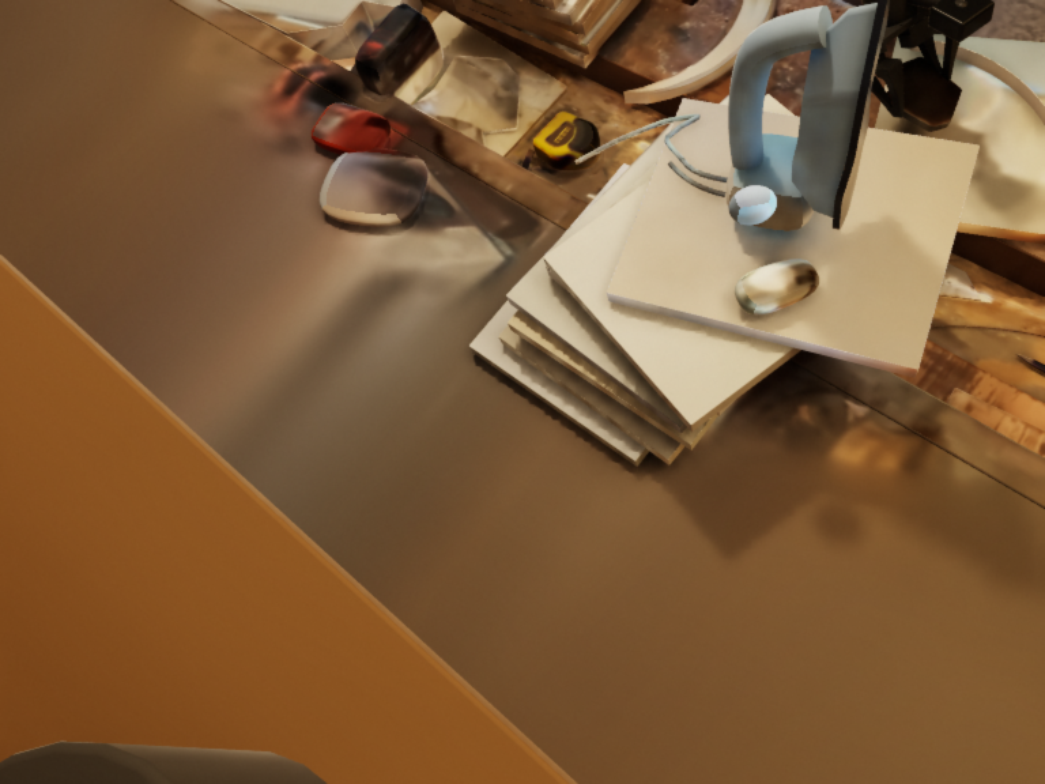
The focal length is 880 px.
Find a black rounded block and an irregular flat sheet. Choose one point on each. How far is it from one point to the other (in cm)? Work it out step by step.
Black rounded block: pixel (414, 64), depth ≈ 126.0 cm
Irregular flat sheet: pixel (474, 93), depth ≈ 125.4 cm
Difference across the image ≈ 9.6 cm
Depth difference = 126.0 − 125.4 = 0.6 cm
Distance = √(difference across the image² + depth difference²) = √(9.6² + 0.6²) = 9.6 cm
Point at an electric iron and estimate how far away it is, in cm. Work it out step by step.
Position in the image: (823, 172)
Edges: (729, 96), (869, 122)
Size in the image = √((869 − 729)² + (122 − 96)²) = 142 px
Real size ≈ 12.0 cm
Distance = focal length × real size / size in the image = 880 × 12.0 / 142 = 74.4 cm
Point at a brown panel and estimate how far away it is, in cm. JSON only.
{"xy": [610, 21], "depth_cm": 117.2}
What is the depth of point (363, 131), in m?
1.208
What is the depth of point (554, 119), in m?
1.201
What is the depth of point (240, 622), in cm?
40.1
